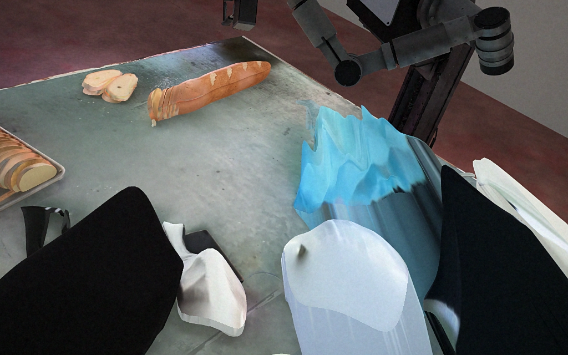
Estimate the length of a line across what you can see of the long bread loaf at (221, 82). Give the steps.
Real size: about 8.7 cm
Endpoints: (217, 69), (226, 96)
Size in pixels = sqrt((226 - 217)^2 + (96 - 69)^2) = 28 px
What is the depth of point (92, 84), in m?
1.42
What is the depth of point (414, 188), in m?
1.15
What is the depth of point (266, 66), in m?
1.70
